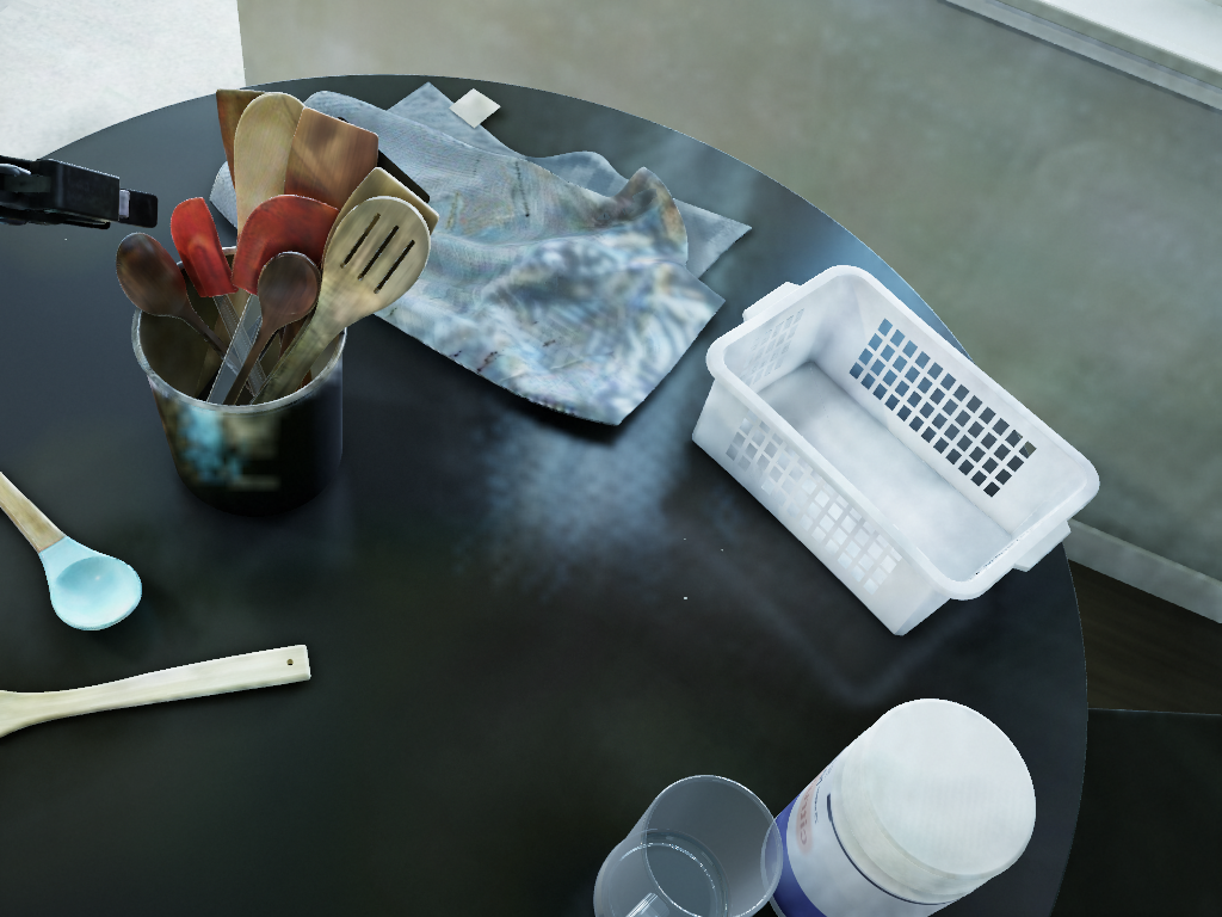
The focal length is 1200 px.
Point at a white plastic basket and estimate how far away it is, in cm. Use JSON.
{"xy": [831, 469], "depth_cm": 91.5}
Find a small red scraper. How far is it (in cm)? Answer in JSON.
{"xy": [214, 268], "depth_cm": 84.4}
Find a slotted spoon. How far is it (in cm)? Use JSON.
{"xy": [334, 301], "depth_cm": 82.4}
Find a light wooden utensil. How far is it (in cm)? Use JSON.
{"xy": [56, 707], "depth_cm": 82.4}
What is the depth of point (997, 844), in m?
0.677
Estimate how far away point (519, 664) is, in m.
0.908
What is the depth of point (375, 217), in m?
0.797
